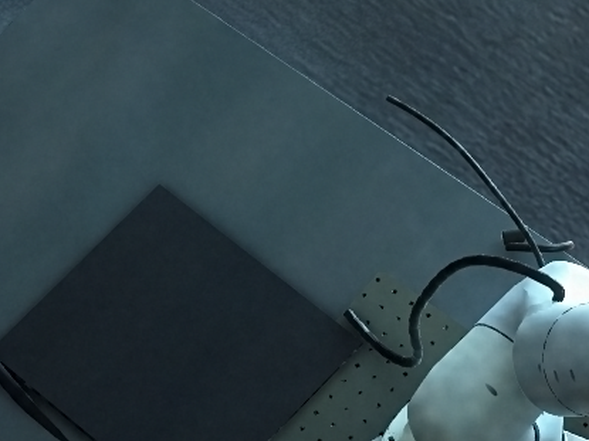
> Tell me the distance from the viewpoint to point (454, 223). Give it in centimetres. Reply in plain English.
Maybe 363 centimeters.
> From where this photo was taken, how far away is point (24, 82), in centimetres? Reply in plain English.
It's roughly 375 centimeters from the lens.
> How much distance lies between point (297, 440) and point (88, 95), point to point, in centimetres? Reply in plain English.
That's roughly 54 centimeters.
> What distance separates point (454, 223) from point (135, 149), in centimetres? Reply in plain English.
Estimated: 40 centimeters.
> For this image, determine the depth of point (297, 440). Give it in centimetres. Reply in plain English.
Maybe 350 centimeters.
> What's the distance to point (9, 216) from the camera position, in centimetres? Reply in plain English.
Approximately 367 centimeters.
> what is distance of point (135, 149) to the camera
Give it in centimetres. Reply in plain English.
It's about 370 centimeters away.
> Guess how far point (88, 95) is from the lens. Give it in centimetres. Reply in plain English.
374 centimeters from the camera.
